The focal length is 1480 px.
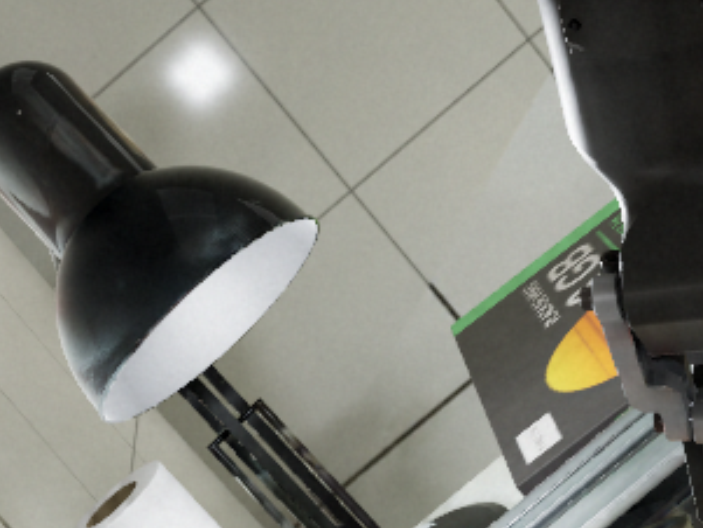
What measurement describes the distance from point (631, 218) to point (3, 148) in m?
0.354

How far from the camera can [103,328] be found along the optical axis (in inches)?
22.36

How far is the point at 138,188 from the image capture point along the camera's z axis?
0.590 meters

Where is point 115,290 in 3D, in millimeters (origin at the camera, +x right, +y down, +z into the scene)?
(-90, 10, 566)

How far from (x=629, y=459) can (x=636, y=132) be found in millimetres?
353

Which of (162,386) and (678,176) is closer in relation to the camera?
(678,176)

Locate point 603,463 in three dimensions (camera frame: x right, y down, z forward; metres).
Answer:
(0.114, 0.090, 0.665)

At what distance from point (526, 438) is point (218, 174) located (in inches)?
10.74

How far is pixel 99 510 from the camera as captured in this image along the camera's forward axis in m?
0.818

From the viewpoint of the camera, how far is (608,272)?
333mm

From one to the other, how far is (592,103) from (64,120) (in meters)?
0.333

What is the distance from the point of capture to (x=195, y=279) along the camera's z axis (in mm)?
559

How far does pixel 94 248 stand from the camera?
578 mm

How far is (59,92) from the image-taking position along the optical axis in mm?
619

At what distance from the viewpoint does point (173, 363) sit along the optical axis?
666 mm
